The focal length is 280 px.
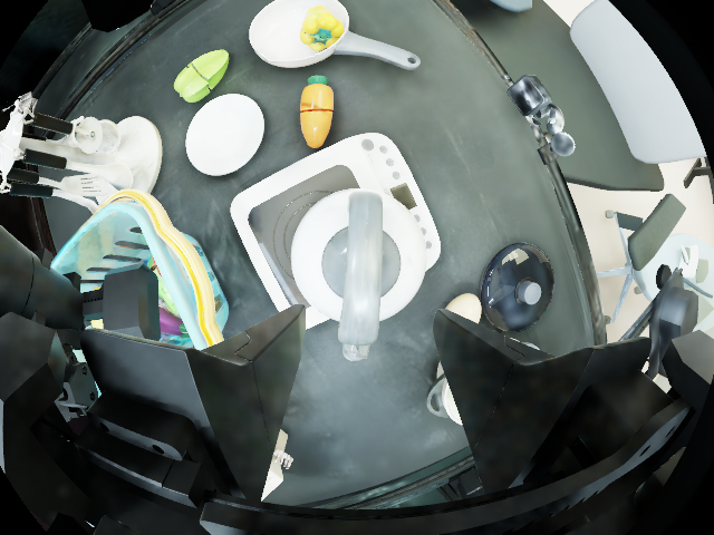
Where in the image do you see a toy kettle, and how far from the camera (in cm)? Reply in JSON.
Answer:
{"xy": [363, 235], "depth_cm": 15.2}

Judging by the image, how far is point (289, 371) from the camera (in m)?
0.084

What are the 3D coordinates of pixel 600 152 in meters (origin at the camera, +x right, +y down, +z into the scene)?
(0.651, -0.308, 0.506)

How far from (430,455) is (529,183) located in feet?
1.334

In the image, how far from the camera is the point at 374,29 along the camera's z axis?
26.5 centimetres

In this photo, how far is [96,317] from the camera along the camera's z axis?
0.150 metres

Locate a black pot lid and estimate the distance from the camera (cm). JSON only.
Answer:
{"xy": [507, 288], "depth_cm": 29.9}

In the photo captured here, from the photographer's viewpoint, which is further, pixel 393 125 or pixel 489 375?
pixel 393 125

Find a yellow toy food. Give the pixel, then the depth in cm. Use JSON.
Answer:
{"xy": [312, 22], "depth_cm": 21.7}

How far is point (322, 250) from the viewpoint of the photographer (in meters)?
0.201

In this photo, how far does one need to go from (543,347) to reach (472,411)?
1.154 ft

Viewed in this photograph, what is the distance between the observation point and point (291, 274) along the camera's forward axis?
0.272 metres

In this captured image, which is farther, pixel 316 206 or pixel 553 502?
pixel 316 206

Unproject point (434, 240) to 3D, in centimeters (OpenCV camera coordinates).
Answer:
(8.0, -2.8, 28.1)

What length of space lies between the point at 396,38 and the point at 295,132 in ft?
0.593

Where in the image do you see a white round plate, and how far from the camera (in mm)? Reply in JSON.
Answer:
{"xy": [238, 135], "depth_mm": 278}

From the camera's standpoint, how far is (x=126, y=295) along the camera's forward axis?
0.501ft

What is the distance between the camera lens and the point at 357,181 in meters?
0.261

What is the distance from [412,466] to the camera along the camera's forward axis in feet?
1.149

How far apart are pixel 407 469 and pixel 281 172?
0.442m

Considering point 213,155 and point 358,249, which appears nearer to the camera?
point 358,249
